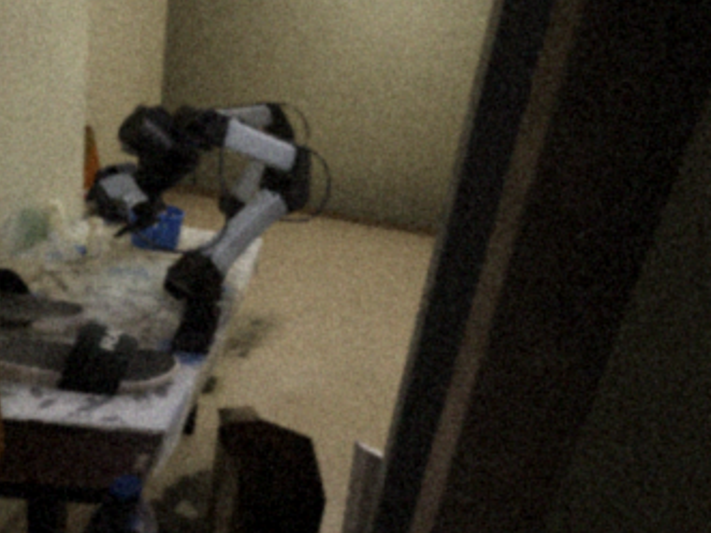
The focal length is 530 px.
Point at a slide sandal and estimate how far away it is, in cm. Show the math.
Pixel: (76, 370)
Edges: (83, 393), (94, 320)
Apparent span = √((94 - 83)² + (393 - 320)²) = 74 px
Physical span ≈ 11.1 cm
Distance from the camera = focal length · physical span / apparent span = 530 · 11.1 / 74 = 79.5 cm
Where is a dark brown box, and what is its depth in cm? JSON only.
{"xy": [248, 508], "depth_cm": 122.3}
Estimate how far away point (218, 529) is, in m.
1.473
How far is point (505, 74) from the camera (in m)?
0.357
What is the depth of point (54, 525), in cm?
76.3
